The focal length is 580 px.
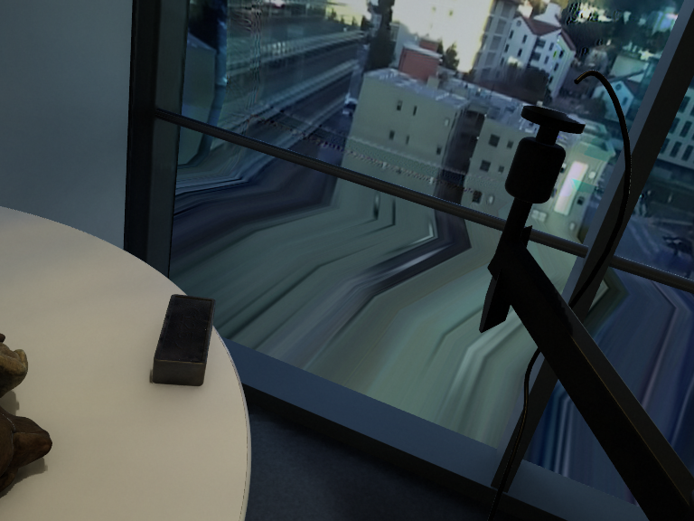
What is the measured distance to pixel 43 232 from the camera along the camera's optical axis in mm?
795

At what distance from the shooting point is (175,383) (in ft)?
1.889

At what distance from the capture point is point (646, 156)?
56.70 inches

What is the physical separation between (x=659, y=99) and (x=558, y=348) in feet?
4.178

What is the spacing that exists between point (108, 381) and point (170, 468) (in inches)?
4.96

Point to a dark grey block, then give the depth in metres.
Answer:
(173, 355), 0.574 metres

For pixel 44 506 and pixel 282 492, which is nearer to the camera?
pixel 44 506

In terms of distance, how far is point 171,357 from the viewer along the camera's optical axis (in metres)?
0.570

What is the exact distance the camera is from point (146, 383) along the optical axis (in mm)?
573

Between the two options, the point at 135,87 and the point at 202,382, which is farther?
the point at 135,87

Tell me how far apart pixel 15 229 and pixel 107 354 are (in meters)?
0.304

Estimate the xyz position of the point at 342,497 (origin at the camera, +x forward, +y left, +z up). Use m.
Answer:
(1.884, 0.014, -0.773)

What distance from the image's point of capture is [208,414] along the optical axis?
1.807 feet

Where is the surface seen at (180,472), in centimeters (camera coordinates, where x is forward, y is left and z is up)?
(48.5, 13.8, -17.6)

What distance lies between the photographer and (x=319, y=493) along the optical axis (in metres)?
1.883

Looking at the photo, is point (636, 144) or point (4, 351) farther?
point (636, 144)

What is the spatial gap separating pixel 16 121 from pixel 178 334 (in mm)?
1195

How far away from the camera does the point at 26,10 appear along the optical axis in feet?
4.666
